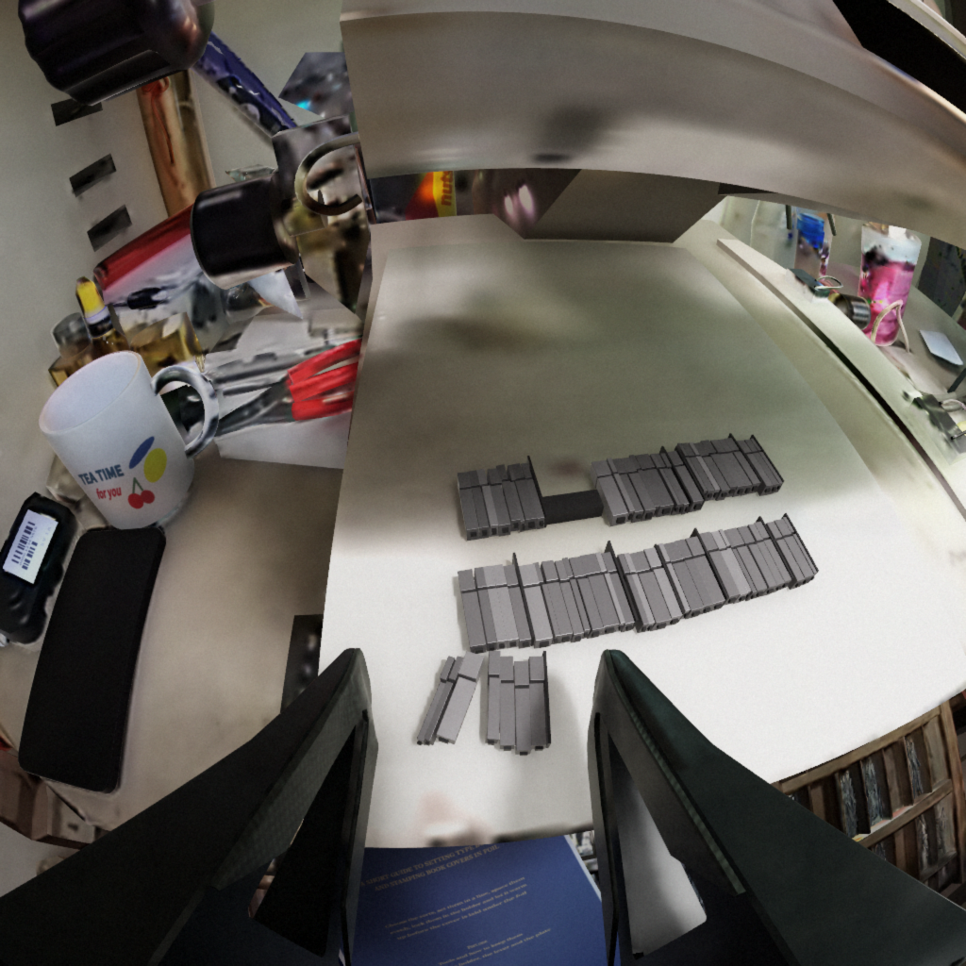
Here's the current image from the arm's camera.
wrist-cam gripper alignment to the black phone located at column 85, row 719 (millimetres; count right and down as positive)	(-213, +120)
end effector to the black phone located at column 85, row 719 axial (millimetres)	39
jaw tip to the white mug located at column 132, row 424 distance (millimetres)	262
